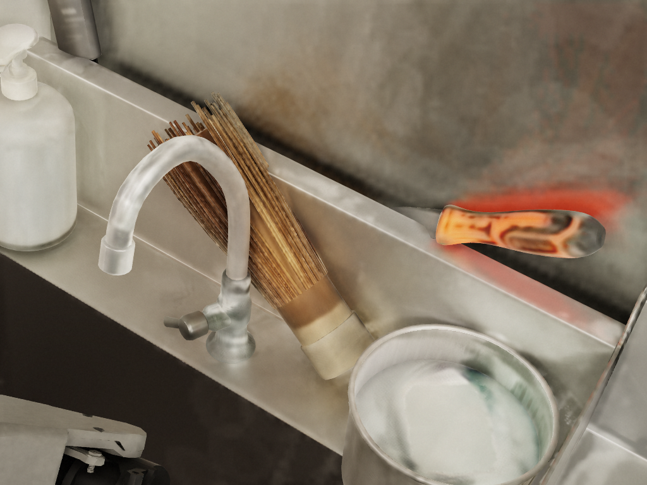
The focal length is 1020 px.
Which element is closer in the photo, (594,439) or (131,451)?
(131,451)

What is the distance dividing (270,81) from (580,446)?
39.1 centimetres

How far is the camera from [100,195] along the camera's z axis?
1.011 metres

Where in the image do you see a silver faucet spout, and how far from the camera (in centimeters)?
[193, 147], 70.2 centimeters

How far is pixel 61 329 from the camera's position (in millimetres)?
977

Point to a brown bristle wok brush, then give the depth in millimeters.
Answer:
(301, 276), 852 millimeters

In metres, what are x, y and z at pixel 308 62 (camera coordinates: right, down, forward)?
(-0.012, -0.147, 0.830)

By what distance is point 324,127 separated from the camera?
85.5cm

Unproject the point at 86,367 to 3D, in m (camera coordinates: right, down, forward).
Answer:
(-0.229, 0.121, 0.986)

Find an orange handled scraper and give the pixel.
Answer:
(574,238)

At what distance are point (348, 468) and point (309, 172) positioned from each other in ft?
0.818

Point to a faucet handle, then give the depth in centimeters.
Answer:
(198, 322), 86.1 centimeters

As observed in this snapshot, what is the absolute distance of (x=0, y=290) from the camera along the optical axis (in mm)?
999

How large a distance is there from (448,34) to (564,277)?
21.0 centimetres

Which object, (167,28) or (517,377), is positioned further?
(167,28)

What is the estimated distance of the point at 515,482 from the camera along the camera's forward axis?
0.716 meters

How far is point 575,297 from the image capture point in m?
0.801

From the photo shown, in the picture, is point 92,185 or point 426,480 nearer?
point 426,480

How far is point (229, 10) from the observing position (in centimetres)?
84.9

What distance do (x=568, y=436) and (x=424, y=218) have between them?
224mm

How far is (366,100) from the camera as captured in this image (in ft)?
2.682
